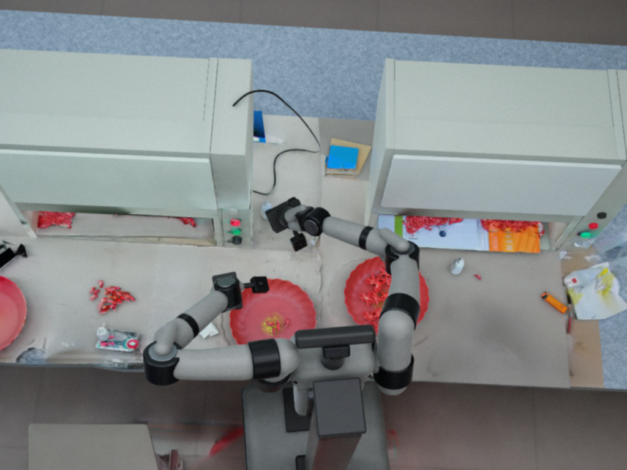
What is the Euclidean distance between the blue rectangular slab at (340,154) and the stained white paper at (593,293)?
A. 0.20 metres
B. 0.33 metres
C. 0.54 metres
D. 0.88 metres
D
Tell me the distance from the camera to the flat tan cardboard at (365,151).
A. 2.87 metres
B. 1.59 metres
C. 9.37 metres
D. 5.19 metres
A
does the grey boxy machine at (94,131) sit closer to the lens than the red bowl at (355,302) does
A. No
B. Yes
B
